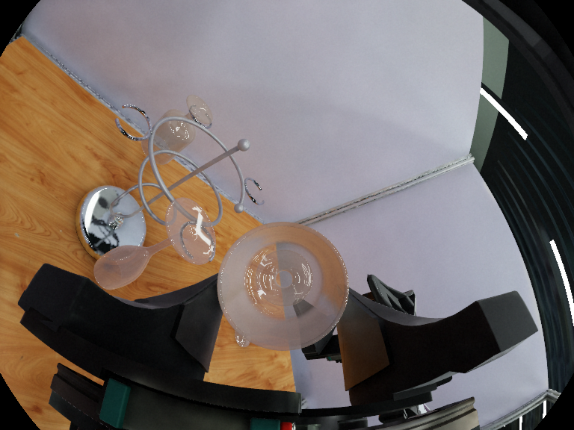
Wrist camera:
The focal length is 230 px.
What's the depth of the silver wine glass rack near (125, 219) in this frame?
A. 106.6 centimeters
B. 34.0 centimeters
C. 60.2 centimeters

B

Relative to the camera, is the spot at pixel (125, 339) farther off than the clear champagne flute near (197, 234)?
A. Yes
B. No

B

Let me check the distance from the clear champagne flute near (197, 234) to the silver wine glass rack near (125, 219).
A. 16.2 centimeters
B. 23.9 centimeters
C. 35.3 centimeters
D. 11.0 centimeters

B

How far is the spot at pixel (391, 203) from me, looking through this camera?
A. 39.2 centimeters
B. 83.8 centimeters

B

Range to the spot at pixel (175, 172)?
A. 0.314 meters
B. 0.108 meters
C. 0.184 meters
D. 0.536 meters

D

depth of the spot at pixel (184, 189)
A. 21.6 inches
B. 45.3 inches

A

